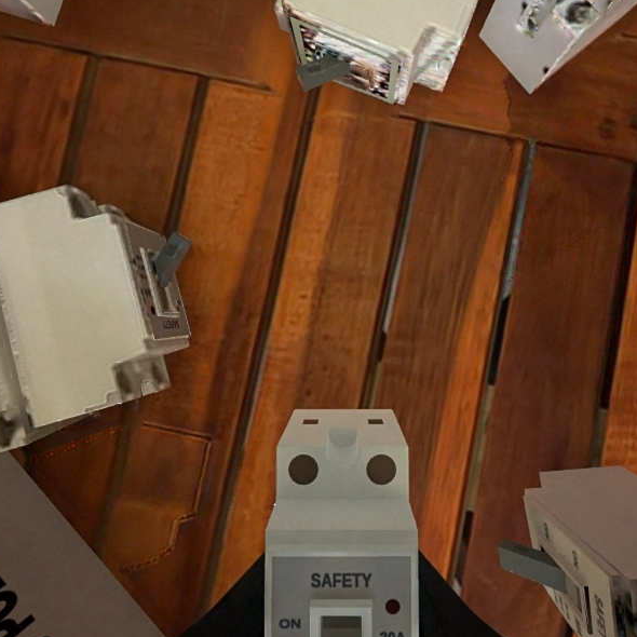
How far back is the spot at pixel 523,557 relative to the white circuit breaker seen at 348,465, as seen by the camera? (in mm)
29 millimetres
Checking: how far is the spot at pixel 570,573 from my camera right now? (in mm)
115 millimetres
How far from the camera would you say the spot at pixel 541,15 is? (in mm)
130 millimetres
Say the depth of the spot at pixel 294,441. (in mm)
104 millimetres
How far off is the spot at pixel 83,585 from whoever took this picture? (in mm)
163 millimetres
I'd like the distance from the camera to the spot at pixel 393,90. (in mm)
145 millimetres
